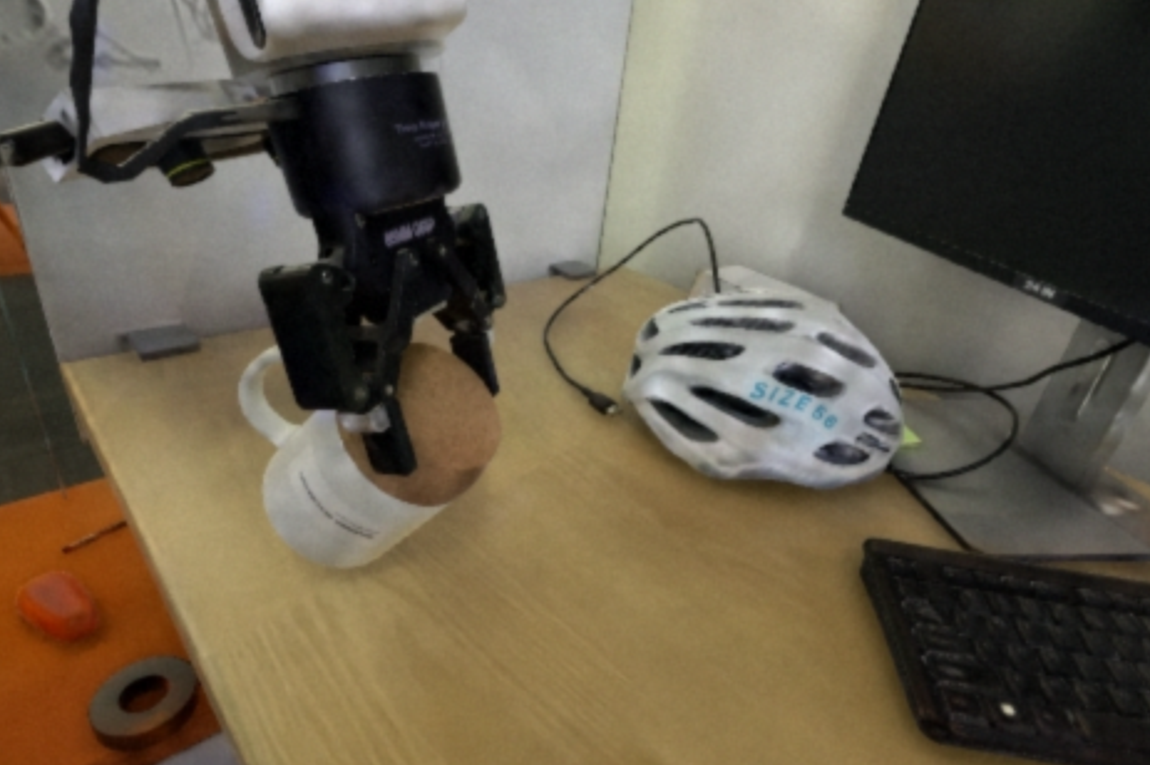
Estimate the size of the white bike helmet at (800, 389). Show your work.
Physical span ≈ 23.0 cm
Endpoints: (629, 371), (901, 400)
Apparent span = √((901 − 629)² + (400 − 371)²) = 274 px
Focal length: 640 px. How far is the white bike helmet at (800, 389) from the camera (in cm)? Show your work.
Distance = focal length × physical span / apparent span = 640 × 23.0 / 274 = 53.7 cm
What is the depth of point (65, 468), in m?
1.631
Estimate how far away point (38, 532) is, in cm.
69.3
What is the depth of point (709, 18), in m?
0.906
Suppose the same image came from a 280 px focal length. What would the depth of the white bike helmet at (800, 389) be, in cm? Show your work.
Distance = focal length × physical span / apparent span = 280 × 23.0 / 274 = 23.5 cm
